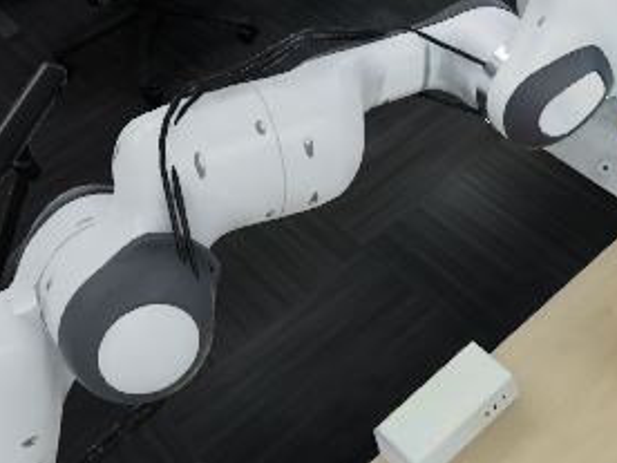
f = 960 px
- Could you estimate how far the white box at (445,426) is from the camera?
- 1.20 meters
- Please report the distance between the lens and the spot at (155,227).
- 0.72 meters
- Tell me how far into the scene the spot at (515,106) sits, measured from the camera.
- 0.81 meters
- So how far away from us is the spot at (374,162) in this picture?
- 2.67 meters
- The spot at (470,392) closer than the spot at (282,251)? (yes/no)
- yes
- please estimate depth for the spot at (314,354)
- 2.34 meters
- How far off is the spot at (155,227) from the white box at (445,426)?
- 0.61 meters
- How far away from the viewer does the spot at (300,238) sit?
- 2.57 meters
